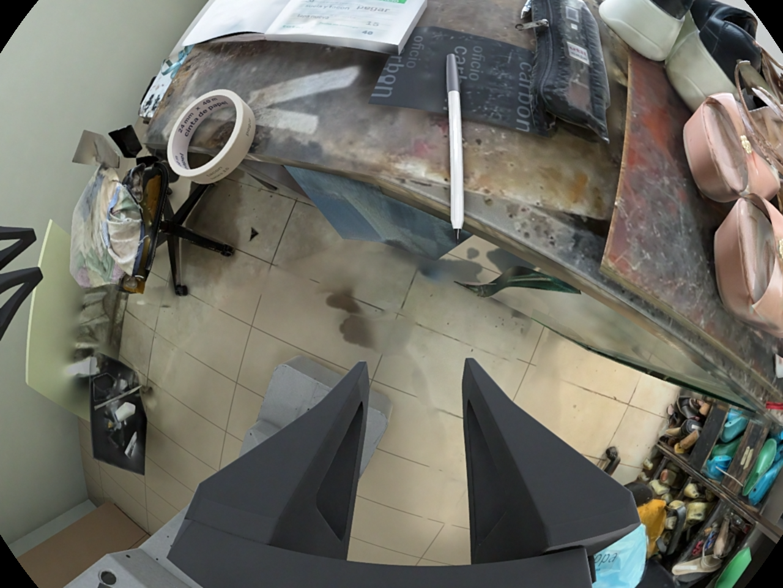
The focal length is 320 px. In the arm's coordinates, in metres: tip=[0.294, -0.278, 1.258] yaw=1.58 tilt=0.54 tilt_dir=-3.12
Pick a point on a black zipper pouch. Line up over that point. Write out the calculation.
Black zipper pouch: pixel (558, 30)
Spot straight below the gripper: (420, 298)
Gap right in the picture: about 0.143 m
Gap up in the picture: about 0.281 m
Picture right, in the arm's axes = (cos(yaw), sin(yaw)) = (cos(1.58), sin(1.58)) = (-0.009, 1.000)
Picture up, in the arm's axes = (-sin(yaw), cos(yaw)) = (-1.000, -0.009)
Move = gap right * picture right + gap up * picture up = 0.143 * (-0.009, 1.000) + 0.281 * (-1.000, -0.009) = (-0.282, 0.140) m
Goal = tip + move = (0.294, -0.278) + (-0.282, 0.140) = (0.012, -0.138) m
Length of the move = sqrt((-0.282)^2 + 0.140^2) = 0.315 m
Lined up before moving (within 0.02 m)? 0.315 >= 0.02, so no
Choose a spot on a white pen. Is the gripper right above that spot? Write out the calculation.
White pen: pixel (456, 111)
Spot straight below the gripper: (420, 298)
Gap right in the picture: about 0.035 m
Gap up in the picture: about 0.181 m
Picture right, in the arm's axes = (cos(yaw), sin(yaw)) = (cos(1.58), sin(1.58)) = (-0.009, 1.000)
Picture up, in the arm's axes = (-sin(yaw), cos(yaw)) = (-1.000, -0.009)
Move = gap right * picture right + gap up * picture up = 0.035 * (-0.009, 1.000) + 0.181 * (-1.000, -0.009) = (-0.181, 0.033) m
Goal = tip + move = (0.294, -0.278) + (-0.181, 0.033) = (0.113, -0.245) m
Length of the move = sqrt((-0.181)^2 + 0.033^2) = 0.184 m
Lined up (within 0.02 m)? 0.184 >= 0.02, so no
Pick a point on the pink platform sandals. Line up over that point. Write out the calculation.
Pink platform sandals: pixel (712, 141)
Spot straight below the gripper: (420, 298)
Gap right in the picture: about 0.245 m
Gap up in the picture: about 0.151 m
Picture right, in the arm's axes = (cos(yaw), sin(yaw)) = (cos(1.58), sin(1.58)) = (-0.009, 1.000)
Picture up, in the arm's axes = (-sin(yaw), cos(yaw)) = (-1.000, -0.009)
Move = gap right * picture right + gap up * picture up = 0.245 * (-0.009, 1.000) + 0.151 * (-1.000, -0.009) = (-0.153, 0.244) m
Goal = tip + move = (0.294, -0.278) + (-0.153, 0.244) = (0.141, -0.034) m
Length of the move = sqrt((-0.153)^2 + 0.244^2) = 0.288 m
Lined up before moving (within 0.02 m)? 0.288 >= 0.02, so no
